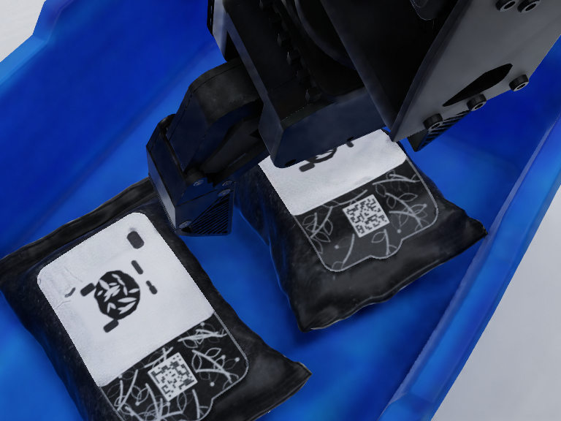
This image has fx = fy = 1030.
Say whether point 151,124 sits closer to the lens than point 448,408 does. Return a boolean.
false

Could you estimate how far point 296,418 is from the camera (cm)? Roughly is fine. Just the number.
42

What distance is point 44,43 from the camera at (cm)? Roughly is fine. Just the number.
47

distance camera point 270,233
Give it in cm. Roughly is fine. Just the number.
44

